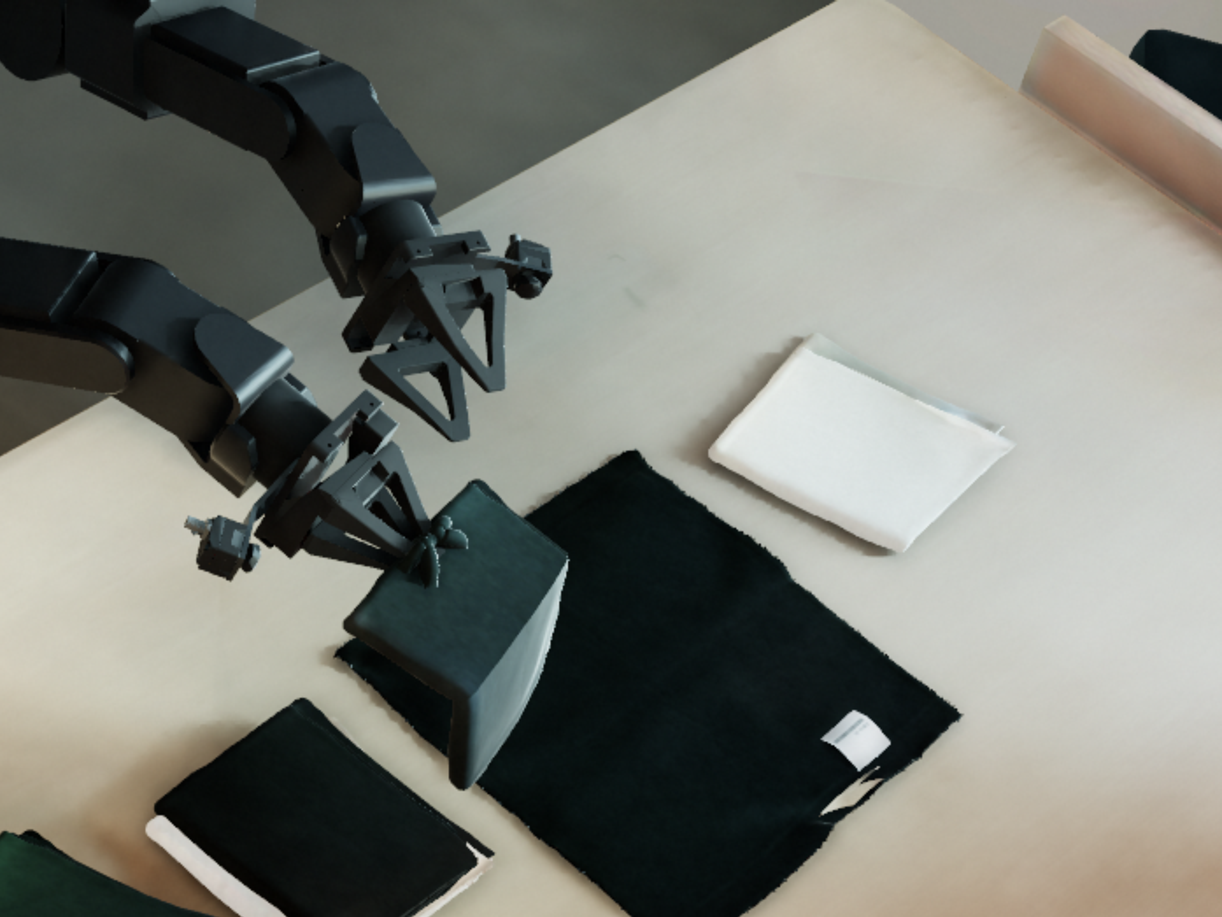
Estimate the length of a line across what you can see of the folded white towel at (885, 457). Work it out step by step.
Actual size ≈ 16.3 cm
Opposite edges: (758, 394), (958, 494)
Apparent size = √((958 - 758)² + (494 - 394)²) = 224 px
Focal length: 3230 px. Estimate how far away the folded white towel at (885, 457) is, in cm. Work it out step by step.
Distance = focal length · actual size / apparent size = 3230 · 16.3 / 224 = 235.0 cm
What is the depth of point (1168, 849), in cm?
214.5
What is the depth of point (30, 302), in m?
1.902
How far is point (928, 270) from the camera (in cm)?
249.8
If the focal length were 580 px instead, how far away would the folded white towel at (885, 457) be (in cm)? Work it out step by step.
Distance = focal length · actual size / apparent size = 580 · 16.3 / 224 = 42.2 cm
